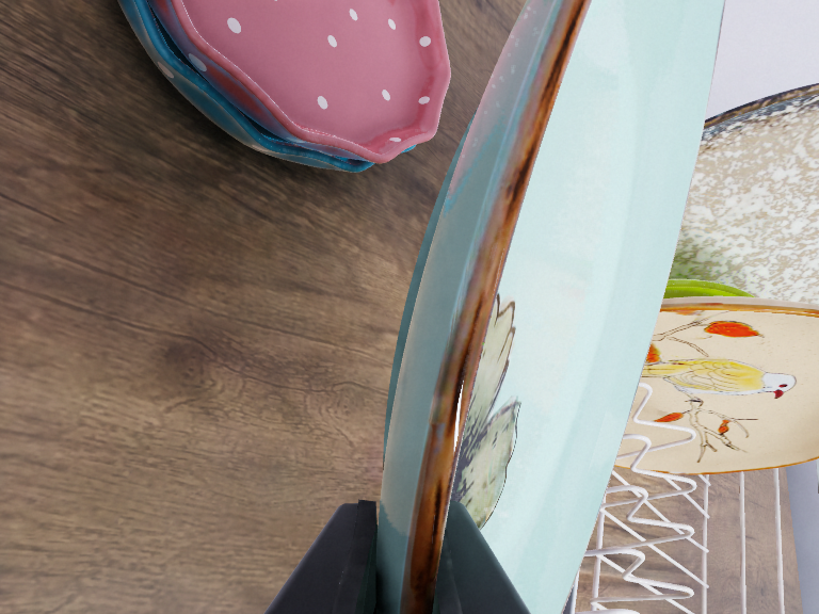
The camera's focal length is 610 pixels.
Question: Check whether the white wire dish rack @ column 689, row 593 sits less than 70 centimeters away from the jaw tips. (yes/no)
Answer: Yes

